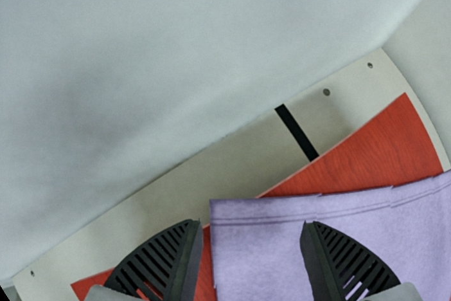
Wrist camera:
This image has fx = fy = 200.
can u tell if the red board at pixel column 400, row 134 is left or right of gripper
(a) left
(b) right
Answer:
b
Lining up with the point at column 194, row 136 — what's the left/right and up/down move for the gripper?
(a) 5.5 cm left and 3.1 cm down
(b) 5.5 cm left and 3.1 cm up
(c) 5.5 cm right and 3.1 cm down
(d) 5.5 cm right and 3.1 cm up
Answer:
b
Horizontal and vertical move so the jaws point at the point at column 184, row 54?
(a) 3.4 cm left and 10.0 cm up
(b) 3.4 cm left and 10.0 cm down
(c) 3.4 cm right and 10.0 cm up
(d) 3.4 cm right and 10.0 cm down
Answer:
a
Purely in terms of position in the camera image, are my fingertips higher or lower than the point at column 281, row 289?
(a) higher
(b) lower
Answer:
a
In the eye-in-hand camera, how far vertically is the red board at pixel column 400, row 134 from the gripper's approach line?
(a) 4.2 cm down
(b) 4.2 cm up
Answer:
b
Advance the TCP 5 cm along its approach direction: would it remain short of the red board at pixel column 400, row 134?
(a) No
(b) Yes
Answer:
b
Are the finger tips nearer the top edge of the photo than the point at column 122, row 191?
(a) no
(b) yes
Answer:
a
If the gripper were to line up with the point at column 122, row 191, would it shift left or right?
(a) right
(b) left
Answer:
b
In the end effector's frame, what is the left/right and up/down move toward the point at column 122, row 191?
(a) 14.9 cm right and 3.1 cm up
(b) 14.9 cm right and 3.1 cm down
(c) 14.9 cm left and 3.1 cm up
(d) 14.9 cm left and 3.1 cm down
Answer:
d
